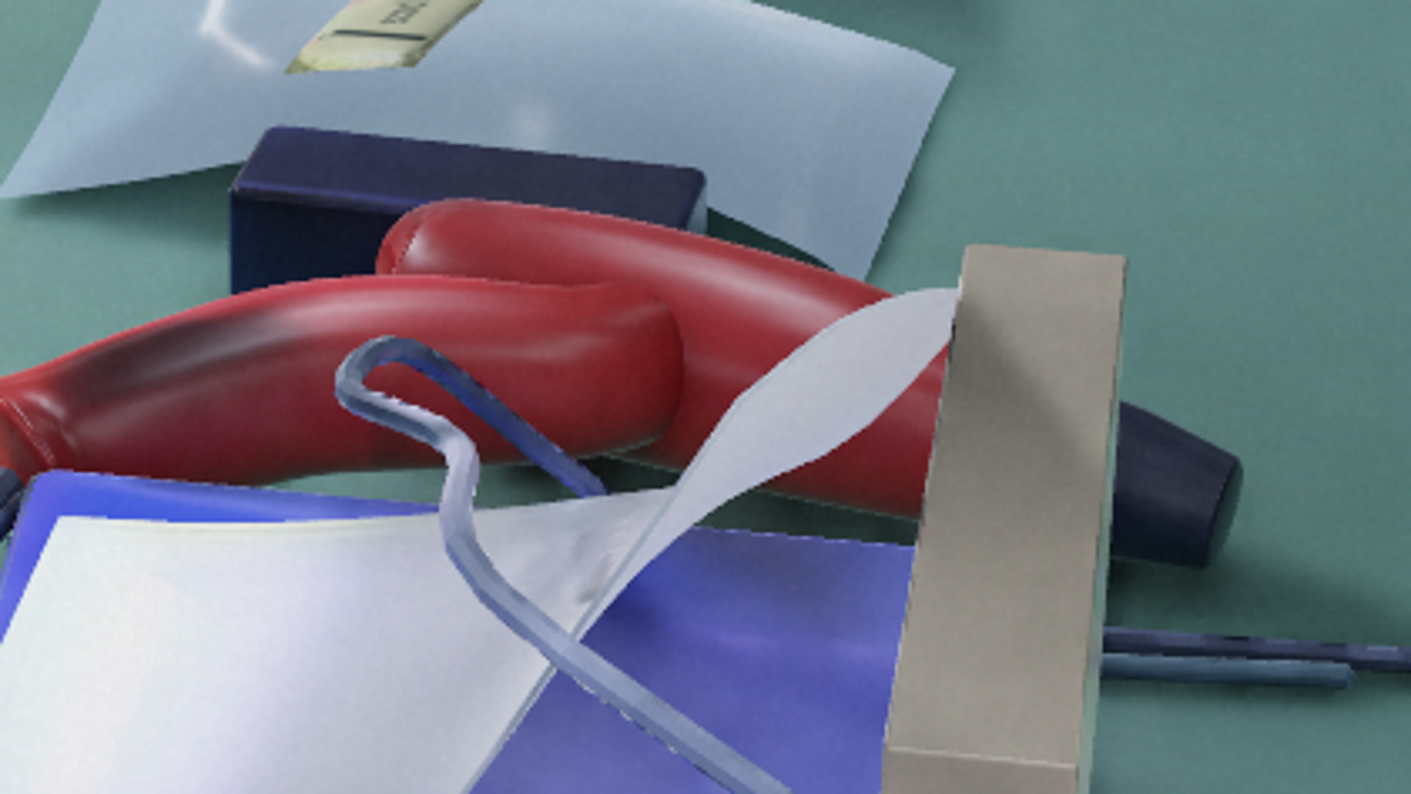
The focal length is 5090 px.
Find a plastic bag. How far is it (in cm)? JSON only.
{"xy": [219, 55], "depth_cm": 170.8}
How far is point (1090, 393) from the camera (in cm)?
118.7
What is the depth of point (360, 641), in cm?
128.0
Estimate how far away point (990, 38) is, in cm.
179.0
